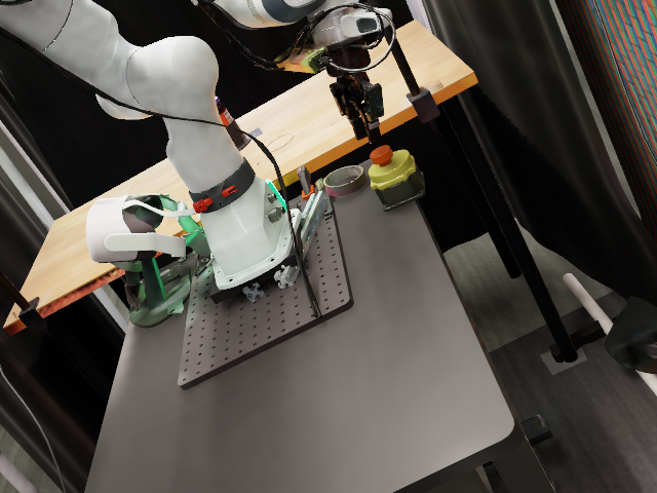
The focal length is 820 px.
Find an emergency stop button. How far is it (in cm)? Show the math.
Location: (393, 172)
Opposite edges: (380, 146), (408, 202)
Apparent size = √((408 − 380)² + (202 − 146)²) = 63 px
Real size ≈ 10.9 cm
Depth = focal length × real size / apparent size = 820 × 10.9 / 63 = 141.9 cm
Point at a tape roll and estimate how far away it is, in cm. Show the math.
Location: (336, 192)
Opposite edges: (326, 190), (364, 171)
Apparent size = √((364 − 326)² + (190 − 171)²) = 42 px
Real size ≈ 8.1 cm
Depth = focal length × real size / apparent size = 820 × 8.1 / 42 = 158.1 cm
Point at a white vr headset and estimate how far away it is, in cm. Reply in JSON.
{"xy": [132, 224], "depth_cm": 144.7}
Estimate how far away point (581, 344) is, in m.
2.17
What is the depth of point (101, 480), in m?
1.19
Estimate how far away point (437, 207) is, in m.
2.82
